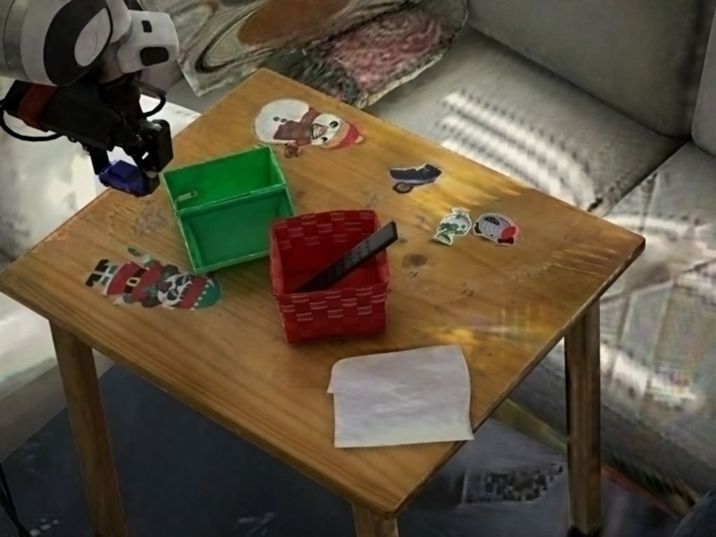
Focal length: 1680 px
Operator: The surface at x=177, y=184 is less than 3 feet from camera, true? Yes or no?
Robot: no
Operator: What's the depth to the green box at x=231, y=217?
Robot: 6.6 feet
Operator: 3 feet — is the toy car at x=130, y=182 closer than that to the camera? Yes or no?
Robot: no
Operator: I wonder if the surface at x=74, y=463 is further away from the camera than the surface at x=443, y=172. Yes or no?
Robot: yes
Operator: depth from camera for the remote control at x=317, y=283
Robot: 6.3 feet
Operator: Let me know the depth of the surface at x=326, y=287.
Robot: 6.2 feet
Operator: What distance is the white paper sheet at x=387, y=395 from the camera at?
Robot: 6.0 feet
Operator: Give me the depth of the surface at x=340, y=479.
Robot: 5.8 feet
